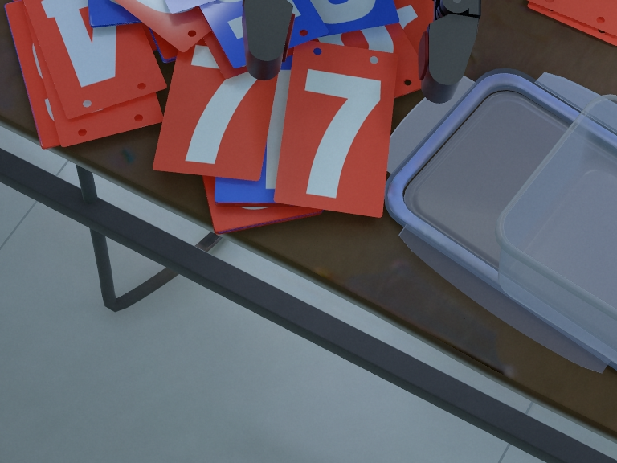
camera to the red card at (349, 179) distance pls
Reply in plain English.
Maybe 110.9 centimeters.

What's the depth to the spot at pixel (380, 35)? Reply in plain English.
I'd estimate 118.5 centimeters.

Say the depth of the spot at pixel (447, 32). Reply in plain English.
108.5 centimeters, roughly.

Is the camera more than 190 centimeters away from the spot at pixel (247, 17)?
No

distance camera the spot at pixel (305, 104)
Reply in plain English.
113.3 centimeters or so.

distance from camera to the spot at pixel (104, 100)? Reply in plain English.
I'd estimate 115.2 centimeters.

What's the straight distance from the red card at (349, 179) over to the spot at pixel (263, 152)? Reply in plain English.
roughly 6.6 centimeters

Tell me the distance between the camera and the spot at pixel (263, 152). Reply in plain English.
About 111.8 centimeters from the camera.

